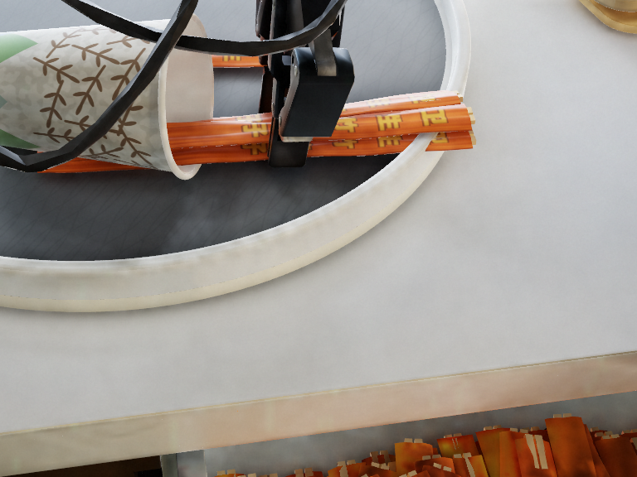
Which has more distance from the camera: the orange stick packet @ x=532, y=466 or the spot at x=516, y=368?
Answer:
The orange stick packet @ x=532, y=466
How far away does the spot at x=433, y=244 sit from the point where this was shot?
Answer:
553 millimetres
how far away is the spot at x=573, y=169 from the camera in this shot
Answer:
601 millimetres
